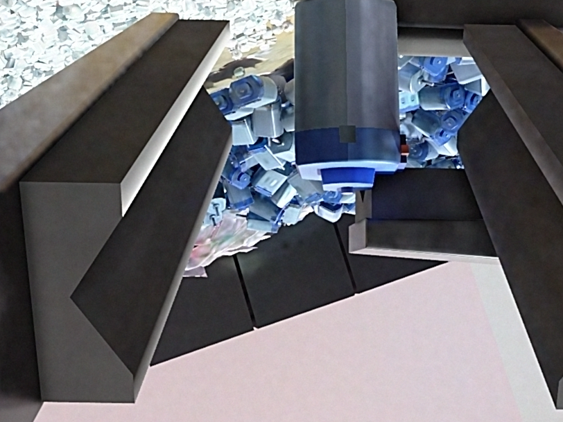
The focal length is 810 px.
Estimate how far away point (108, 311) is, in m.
0.067
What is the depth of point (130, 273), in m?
0.073
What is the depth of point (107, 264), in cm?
7.0
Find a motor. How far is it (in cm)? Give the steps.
Pixel: (354, 29)
Opposite edges: (294, 75), (398, 72)
Span in the image = sqrt((398 - 294)^2 + (75 - 72)^2) = 104 px
Physical span ≈ 1.5 cm
Depth = focal length * physical span / span in the image = 810 * 1.5 / 104 = 11.7 cm
